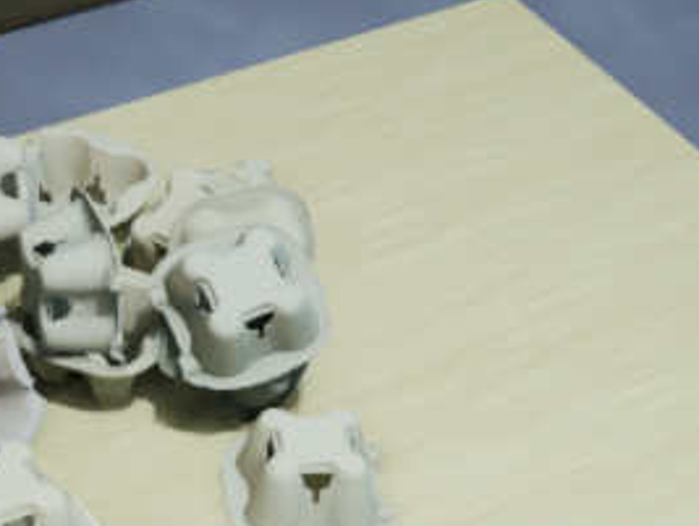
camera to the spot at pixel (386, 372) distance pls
about 5.2 feet
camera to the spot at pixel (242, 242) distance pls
about 4.8 feet
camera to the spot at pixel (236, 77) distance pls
about 6.1 feet
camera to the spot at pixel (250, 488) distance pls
about 4.9 feet
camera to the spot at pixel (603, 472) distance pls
about 5.0 feet
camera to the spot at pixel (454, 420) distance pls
about 5.1 feet
